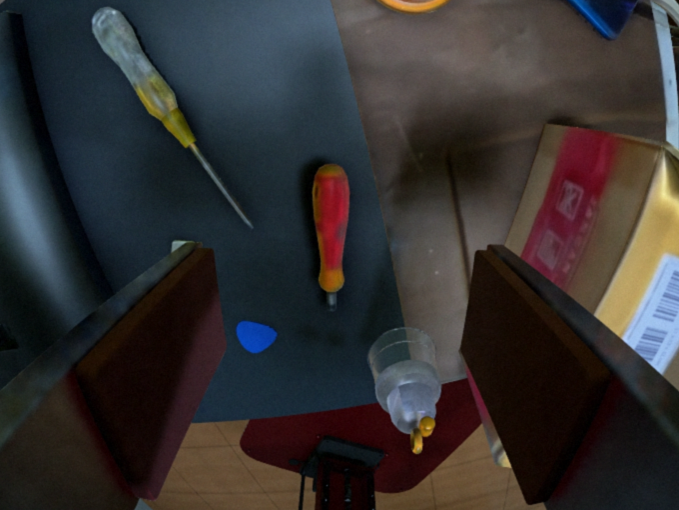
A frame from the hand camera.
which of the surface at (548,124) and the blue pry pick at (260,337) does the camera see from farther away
The blue pry pick at (260,337) is the farther one.
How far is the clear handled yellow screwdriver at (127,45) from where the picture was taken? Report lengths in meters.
Estimated at 0.167 m.
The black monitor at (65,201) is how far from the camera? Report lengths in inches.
Approximately 8.4 in.
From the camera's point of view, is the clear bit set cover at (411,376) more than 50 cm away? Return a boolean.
False
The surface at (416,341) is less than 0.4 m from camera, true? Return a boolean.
True
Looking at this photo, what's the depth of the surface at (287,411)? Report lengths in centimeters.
29.7 cm or so.
